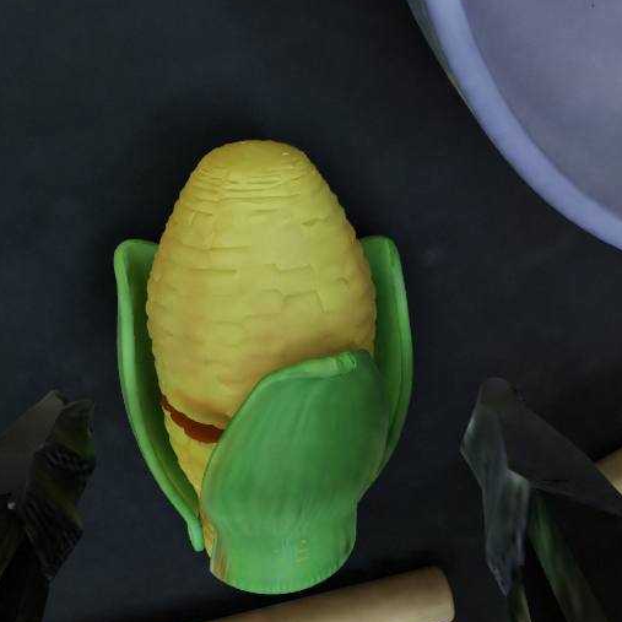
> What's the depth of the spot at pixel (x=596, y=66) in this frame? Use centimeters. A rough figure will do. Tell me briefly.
It's about 12 centimetres away.
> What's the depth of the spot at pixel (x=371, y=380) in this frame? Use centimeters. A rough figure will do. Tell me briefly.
It's about 12 centimetres away.
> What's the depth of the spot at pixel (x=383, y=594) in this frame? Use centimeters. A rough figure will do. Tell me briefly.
It's about 20 centimetres away.
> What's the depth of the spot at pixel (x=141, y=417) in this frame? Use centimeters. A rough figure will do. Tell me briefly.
It's about 13 centimetres away.
